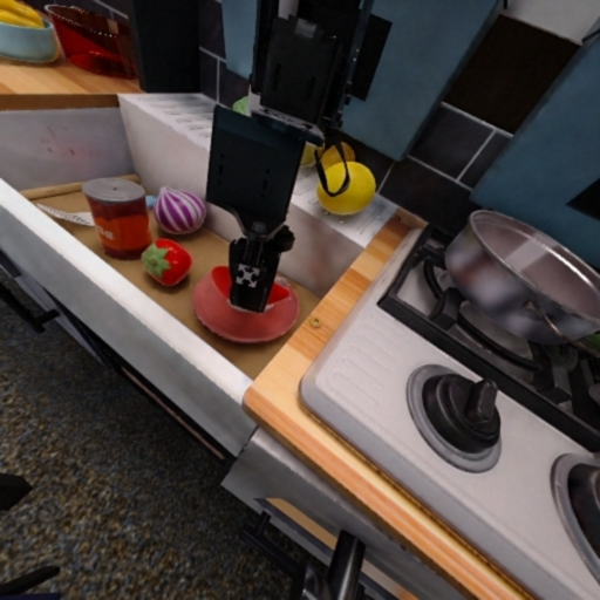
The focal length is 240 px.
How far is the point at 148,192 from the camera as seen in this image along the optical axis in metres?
0.334

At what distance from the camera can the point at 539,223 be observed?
20.5cm

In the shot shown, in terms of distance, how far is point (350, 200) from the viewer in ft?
0.672

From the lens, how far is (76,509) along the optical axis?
423 millimetres

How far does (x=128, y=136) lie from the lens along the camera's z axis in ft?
0.971

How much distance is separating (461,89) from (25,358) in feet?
3.059

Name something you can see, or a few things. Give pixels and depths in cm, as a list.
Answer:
- orange can [114, 229]: 21.2 cm
- purple striped onion [182, 205]: 25.9 cm
- silver metal pot [546, 306]: 11.7 cm
- red toy fruit [171, 259]: 20.9 cm

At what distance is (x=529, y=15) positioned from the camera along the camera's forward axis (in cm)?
17.3

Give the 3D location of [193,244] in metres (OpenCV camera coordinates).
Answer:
(-0.125, -0.066, 0.285)

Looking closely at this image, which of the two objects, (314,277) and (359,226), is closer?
(359,226)

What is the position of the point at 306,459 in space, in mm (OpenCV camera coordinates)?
(3, 69, 104)

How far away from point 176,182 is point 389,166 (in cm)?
25.4

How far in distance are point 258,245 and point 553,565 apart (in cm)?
17.2

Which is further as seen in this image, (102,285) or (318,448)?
(102,285)

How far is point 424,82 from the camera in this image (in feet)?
0.621

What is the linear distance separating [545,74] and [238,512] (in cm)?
80.3

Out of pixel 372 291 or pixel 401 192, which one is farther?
pixel 401 192

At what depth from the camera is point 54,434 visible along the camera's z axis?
474mm
